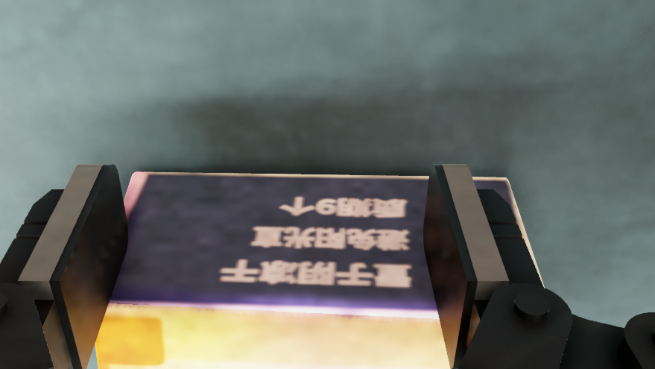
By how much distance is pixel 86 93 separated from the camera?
16.5 cm

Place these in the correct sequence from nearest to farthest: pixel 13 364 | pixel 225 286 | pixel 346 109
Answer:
pixel 13 364
pixel 225 286
pixel 346 109

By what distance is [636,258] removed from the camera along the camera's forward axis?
197 millimetres

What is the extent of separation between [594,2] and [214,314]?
0.104 meters

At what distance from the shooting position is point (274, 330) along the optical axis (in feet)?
0.464

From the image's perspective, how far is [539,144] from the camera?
17.5 centimetres

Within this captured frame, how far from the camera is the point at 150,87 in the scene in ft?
0.540

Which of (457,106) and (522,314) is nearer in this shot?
(522,314)

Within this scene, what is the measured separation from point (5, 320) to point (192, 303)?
0.140 ft

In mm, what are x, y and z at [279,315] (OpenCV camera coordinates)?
(-10, 26, 139)

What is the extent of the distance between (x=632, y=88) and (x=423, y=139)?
0.049 metres

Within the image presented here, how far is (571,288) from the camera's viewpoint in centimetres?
20.3

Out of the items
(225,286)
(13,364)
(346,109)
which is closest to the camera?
(13,364)

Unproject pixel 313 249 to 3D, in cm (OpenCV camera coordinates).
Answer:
(-0.3, 1.4, 15.4)

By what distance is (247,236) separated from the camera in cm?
15.7

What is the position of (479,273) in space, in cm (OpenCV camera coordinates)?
(2.4, 1.4, 11.4)

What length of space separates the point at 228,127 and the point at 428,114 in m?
0.048

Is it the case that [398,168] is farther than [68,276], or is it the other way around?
[398,168]

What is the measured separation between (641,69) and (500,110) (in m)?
0.033

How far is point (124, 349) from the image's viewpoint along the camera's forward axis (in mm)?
145

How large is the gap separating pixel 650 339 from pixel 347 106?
0.088 metres

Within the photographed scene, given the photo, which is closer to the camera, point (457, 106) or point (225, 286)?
point (225, 286)

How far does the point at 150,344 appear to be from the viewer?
0.144 m
